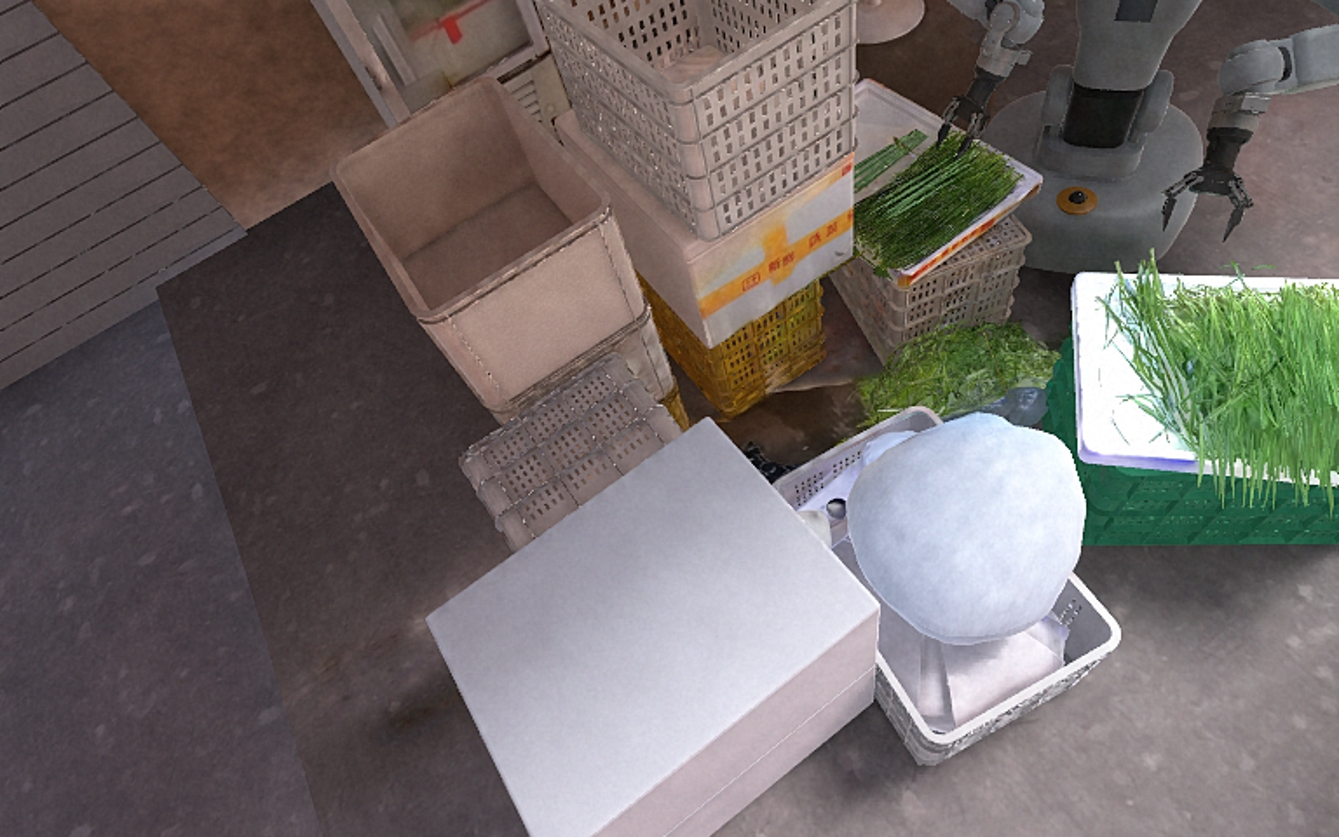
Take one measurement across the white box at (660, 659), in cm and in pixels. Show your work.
True size ≈ 58.5 cm
Endpoints: (500, 774), (824, 543)
Apparent size = √((824 - 500)² + (774 - 543)²) = 398 px
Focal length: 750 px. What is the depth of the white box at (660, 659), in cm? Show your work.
Depth = focal length × true size / apparent size = 750 × 58.5 / 398 = 110.2 cm
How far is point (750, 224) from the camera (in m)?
1.559
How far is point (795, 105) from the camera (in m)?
1.373
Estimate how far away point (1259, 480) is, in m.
1.335
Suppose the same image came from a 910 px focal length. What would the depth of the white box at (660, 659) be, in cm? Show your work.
Depth = focal length × true size / apparent size = 910 × 58.5 / 398 = 133.8 cm
